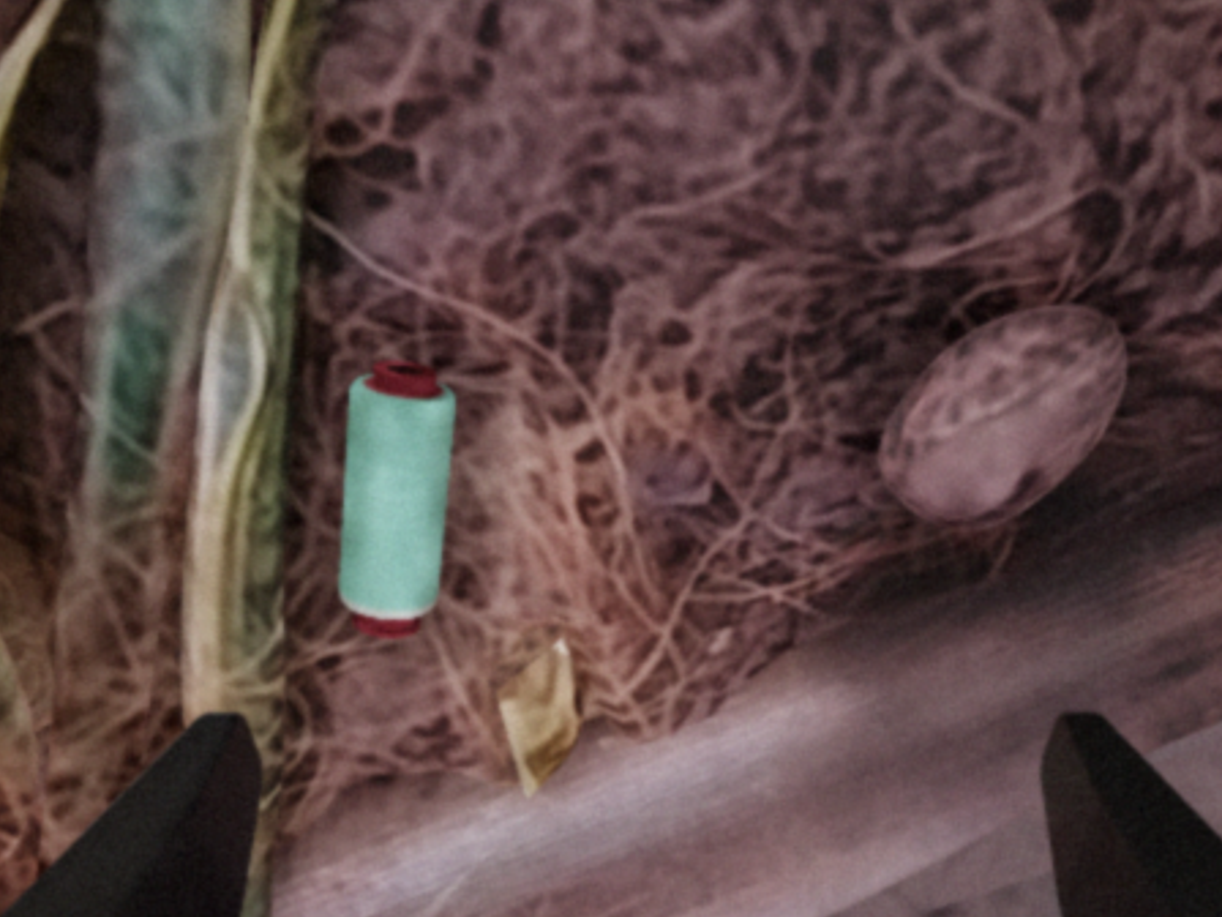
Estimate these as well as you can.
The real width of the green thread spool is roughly 2.0 cm.
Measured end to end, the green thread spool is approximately 5.5 cm.
